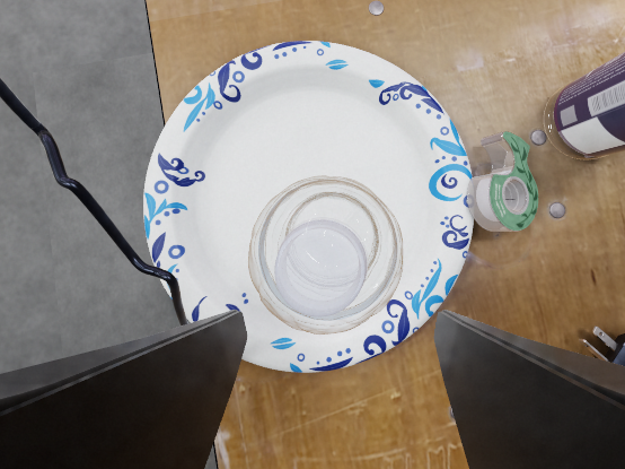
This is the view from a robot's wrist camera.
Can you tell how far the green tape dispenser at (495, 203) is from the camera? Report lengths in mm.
Approximately 233 mm.

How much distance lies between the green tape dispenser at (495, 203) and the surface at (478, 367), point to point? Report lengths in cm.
Approximately 19.9 cm.

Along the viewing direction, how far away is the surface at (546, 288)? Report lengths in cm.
Approximately 27.2 cm.

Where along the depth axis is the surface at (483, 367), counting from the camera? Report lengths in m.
Approximately 0.067 m.

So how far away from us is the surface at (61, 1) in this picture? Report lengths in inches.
Approximately 42.0 in.

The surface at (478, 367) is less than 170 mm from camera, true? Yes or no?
Yes.

